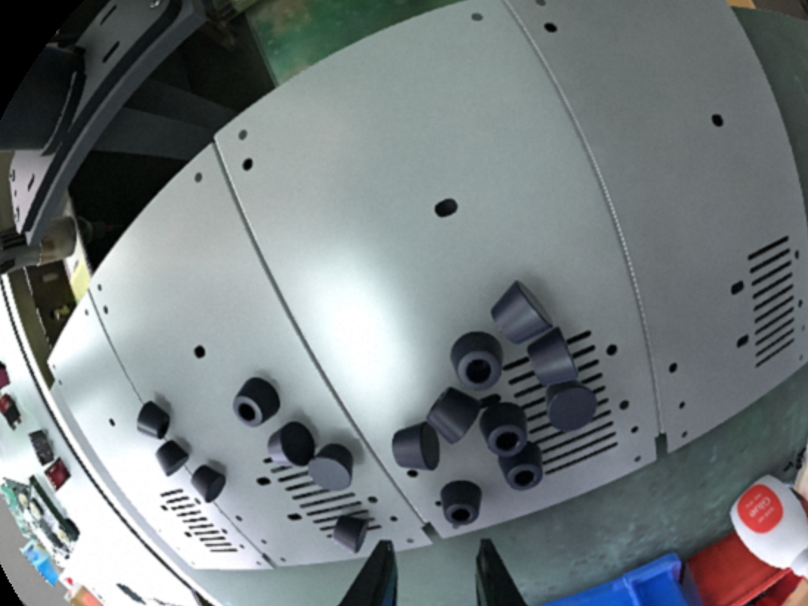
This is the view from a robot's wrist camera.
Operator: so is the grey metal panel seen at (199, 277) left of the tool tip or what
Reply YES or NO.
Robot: YES
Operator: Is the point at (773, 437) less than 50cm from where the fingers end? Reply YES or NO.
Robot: YES
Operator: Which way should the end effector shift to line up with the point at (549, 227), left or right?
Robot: right
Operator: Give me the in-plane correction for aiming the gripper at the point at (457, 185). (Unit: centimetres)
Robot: right: 0.6, up: 11.5
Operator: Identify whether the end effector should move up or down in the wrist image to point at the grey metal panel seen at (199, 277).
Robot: up
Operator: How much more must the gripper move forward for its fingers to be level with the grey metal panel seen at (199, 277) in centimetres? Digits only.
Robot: 4.3
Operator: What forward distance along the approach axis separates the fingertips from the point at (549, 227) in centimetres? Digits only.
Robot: 4.1
